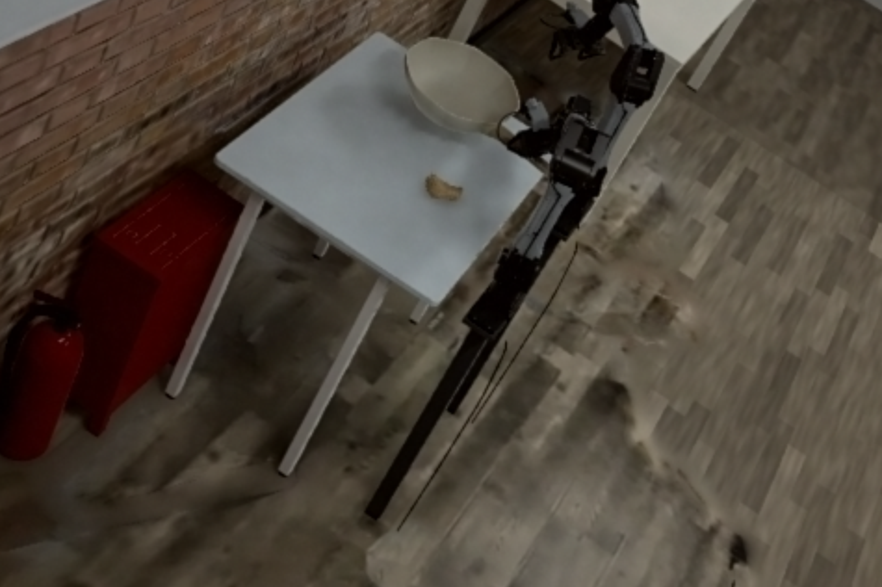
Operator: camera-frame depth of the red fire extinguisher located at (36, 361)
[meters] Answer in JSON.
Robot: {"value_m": 2.96}
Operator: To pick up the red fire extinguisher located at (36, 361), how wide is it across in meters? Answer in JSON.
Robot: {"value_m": 0.15}
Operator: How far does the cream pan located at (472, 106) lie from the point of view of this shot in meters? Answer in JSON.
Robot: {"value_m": 3.53}
